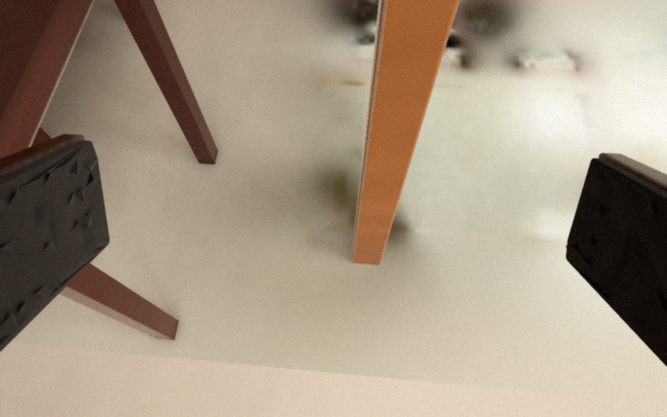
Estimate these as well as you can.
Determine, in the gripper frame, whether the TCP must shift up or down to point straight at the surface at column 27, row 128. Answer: down
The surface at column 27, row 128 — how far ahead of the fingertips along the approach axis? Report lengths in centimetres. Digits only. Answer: 24.1
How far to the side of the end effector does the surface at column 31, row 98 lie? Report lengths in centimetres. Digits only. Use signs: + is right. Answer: -22.6
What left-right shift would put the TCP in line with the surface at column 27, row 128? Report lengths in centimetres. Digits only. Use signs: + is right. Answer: -22.8
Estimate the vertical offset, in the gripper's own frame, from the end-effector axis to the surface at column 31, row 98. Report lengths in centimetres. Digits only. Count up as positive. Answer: -2.1
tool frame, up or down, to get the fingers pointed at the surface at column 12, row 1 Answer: up
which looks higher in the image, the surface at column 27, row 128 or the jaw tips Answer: The surface at column 27, row 128
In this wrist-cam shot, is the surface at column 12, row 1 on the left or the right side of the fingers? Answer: left
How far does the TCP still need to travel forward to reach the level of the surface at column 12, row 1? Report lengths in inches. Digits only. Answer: 12.4
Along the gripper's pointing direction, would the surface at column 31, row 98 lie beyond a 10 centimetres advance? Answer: Yes
